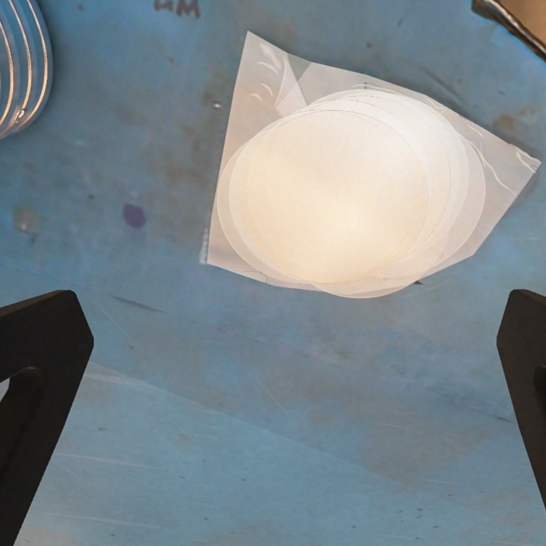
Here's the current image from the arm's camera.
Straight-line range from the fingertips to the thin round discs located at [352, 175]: 2.8 inches.
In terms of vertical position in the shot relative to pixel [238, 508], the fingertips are further up.
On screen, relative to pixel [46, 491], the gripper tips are higher.
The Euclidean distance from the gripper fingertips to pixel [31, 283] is 6.4 inches.
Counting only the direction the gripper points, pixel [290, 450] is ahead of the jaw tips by 3.4 inches.
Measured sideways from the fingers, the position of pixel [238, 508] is 2.2 inches to the left.
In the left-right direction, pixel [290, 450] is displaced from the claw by 0.6 inches to the left.
